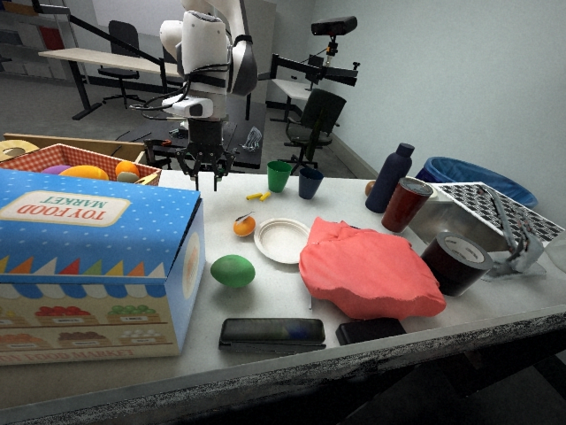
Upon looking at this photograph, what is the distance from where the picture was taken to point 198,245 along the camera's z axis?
14.98 inches

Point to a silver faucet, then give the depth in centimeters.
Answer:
[518,260], 58.3 centimeters

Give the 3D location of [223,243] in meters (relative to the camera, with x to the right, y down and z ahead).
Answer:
(-0.139, 0.071, 0.522)

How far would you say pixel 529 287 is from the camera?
0.582m

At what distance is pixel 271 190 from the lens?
732 mm

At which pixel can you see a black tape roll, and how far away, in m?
(462, 268), 0.456 m

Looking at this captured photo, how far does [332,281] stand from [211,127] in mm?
400

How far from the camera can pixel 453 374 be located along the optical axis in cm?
117.1

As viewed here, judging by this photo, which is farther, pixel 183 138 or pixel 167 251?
pixel 183 138

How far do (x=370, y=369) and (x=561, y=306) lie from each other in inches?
14.87

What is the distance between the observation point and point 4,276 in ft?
0.679

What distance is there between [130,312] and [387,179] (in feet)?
2.213

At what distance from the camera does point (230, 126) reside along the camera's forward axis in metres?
1.286

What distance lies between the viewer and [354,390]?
0.519 meters

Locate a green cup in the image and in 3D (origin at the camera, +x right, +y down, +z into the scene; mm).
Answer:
(276, 177), at (-20, -107, 689)

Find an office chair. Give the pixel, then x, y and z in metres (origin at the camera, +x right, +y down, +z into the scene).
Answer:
(316, 109), at (0.316, -0.983, 2.136)

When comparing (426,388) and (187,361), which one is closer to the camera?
(187,361)

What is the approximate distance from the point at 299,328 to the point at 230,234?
11.35 inches

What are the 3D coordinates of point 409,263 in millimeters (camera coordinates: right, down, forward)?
(281, 113, 499)

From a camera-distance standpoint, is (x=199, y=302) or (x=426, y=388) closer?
(x=199, y=302)

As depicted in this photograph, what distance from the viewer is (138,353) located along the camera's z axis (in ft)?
1.026

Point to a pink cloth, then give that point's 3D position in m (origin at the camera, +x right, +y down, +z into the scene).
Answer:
(328, 259), at (0.086, 0.090, 0.425)
